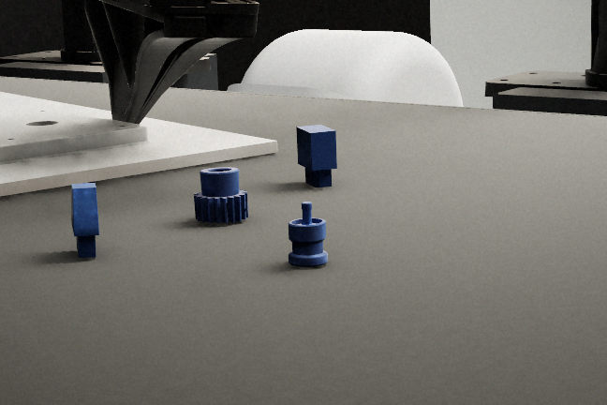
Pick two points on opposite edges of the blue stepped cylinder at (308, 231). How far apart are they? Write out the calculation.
True span ≈ 2.3 cm
Endpoints: (308, 201), (308, 267)
Apparent span = 267 − 201 = 66 px
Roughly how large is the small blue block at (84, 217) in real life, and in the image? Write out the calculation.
True span ≈ 2.8 cm
Endpoints: (82, 183), (87, 257)
Apparent span = √((87 − 82)² + (257 − 183)²) = 74 px
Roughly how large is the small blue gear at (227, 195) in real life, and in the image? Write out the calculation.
True span ≈ 2.2 cm
Endpoints: (194, 195), (247, 195)
Apparent span = 247 − 194 = 53 px
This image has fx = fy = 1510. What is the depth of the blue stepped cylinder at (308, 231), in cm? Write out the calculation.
Depth = focal length × true span / apparent span = 1510 × 2.3 / 66 = 52.6 cm
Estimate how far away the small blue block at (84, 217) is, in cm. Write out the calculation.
Depth = focal length × true span / apparent span = 1510 × 2.8 / 74 = 57.1 cm
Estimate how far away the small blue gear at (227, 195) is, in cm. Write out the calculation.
Depth = focal length × true span / apparent span = 1510 × 2.2 / 53 = 62.7 cm
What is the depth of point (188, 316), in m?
0.479
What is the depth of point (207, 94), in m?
1.028
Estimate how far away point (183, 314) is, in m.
0.481
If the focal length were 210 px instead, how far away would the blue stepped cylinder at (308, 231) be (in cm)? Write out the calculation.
Depth = focal length × true span / apparent span = 210 × 2.3 / 66 = 7.3 cm
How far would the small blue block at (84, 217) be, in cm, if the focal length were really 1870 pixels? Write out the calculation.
Depth = focal length × true span / apparent span = 1870 × 2.8 / 74 = 70.8 cm
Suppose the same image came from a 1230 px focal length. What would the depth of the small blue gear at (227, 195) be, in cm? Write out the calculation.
Depth = focal length × true span / apparent span = 1230 × 2.2 / 53 = 51.1 cm
